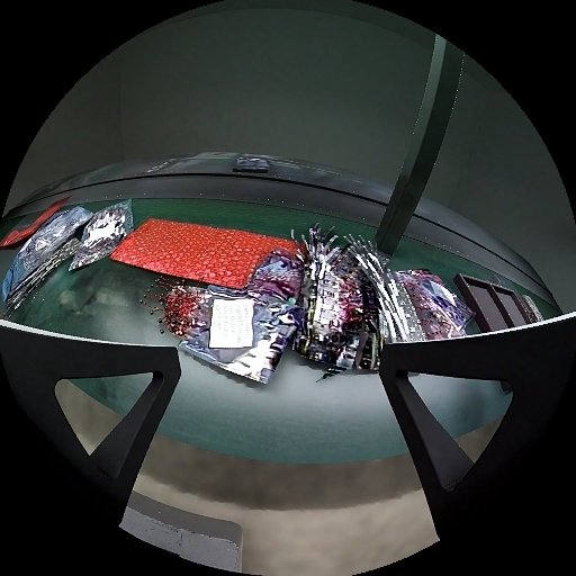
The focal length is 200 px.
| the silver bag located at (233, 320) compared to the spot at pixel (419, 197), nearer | the silver bag located at (233, 320) |
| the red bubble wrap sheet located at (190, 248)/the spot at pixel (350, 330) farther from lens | the red bubble wrap sheet located at (190, 248) |
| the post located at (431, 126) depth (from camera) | 19.0 centimeters |
